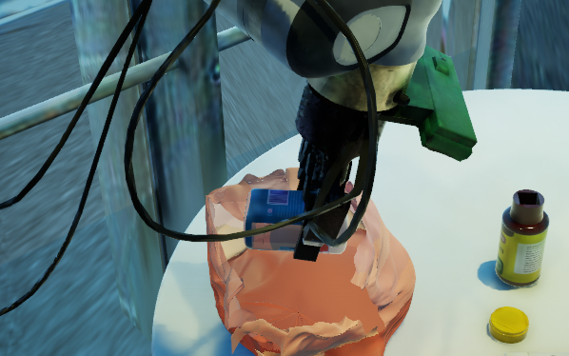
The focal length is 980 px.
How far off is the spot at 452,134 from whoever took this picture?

Approximately 78.8 cm

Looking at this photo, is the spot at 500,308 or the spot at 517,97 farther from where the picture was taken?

The spot at 517,97

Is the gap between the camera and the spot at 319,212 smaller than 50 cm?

No

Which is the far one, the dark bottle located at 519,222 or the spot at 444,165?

The spot at 444,165

